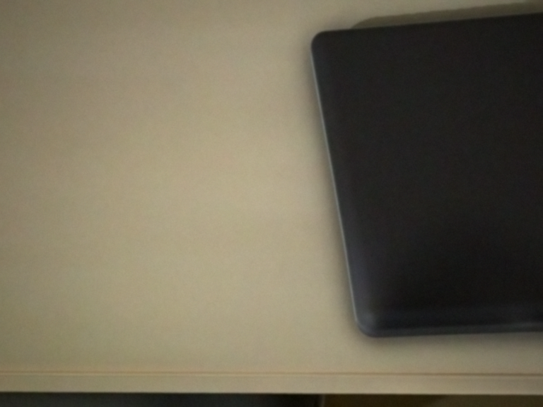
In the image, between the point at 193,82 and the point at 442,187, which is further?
the point at 193,82

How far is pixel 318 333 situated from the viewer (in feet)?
1.41

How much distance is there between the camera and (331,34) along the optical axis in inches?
17.78

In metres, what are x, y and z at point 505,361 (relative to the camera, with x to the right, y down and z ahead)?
(0.063, 0.043, 0.424)

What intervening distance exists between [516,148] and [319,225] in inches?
2.33

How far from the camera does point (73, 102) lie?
1.523 feet

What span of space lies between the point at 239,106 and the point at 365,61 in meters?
0.04

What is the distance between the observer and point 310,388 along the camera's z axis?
1.432ft

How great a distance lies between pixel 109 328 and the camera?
0.43 m

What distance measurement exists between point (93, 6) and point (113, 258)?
8.3 cm

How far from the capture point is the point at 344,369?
426mm

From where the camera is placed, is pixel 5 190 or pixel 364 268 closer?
pixel 364 268

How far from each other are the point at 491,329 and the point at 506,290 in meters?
0.01

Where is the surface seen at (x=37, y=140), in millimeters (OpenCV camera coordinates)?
(-68, -18, 460)

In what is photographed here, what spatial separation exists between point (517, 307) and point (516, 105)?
0.06 meters

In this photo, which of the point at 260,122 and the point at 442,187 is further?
the point at 260,122

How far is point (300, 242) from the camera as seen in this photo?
17.40 inches

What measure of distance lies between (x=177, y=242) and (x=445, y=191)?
0.253 feet

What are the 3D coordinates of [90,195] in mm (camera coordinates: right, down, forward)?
(-52, -2, 452)

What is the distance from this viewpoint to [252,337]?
431 mm

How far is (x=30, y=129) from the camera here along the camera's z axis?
46.1cm
